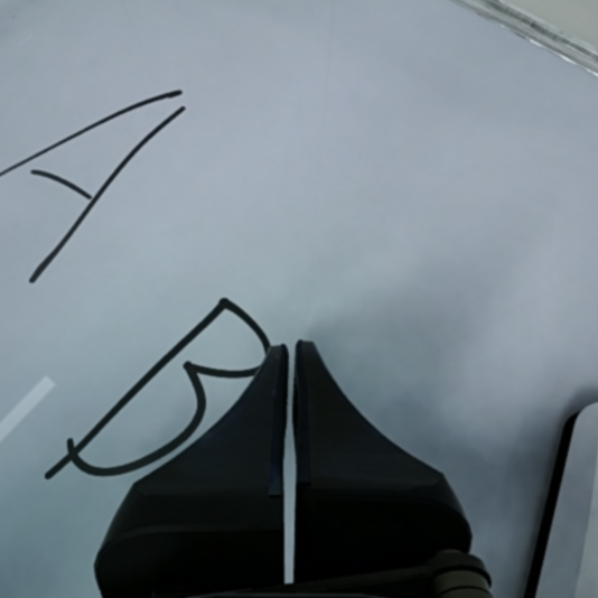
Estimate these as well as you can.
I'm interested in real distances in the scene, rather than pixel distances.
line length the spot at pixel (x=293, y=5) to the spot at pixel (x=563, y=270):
20.6 cm
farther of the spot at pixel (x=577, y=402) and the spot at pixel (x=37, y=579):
the spot at pixel (x=577, y=402)
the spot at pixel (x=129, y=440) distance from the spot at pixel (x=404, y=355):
11.4 cm
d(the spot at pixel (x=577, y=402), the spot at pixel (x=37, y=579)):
21.0 cm
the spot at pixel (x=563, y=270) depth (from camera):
17.4 cm
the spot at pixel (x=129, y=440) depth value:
14.8 cm
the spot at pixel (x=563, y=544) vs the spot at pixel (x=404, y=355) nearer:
the spot at pixel (x=563, y=544)
